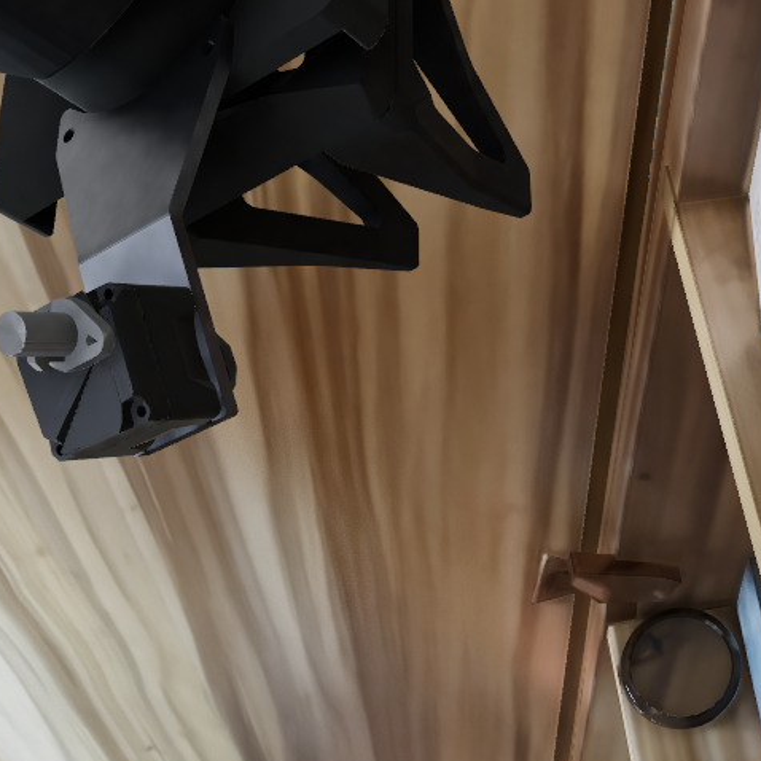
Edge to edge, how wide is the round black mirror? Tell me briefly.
The round black mirror: about 0.072 m.
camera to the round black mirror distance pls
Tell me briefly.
Depth: 0.877 m.
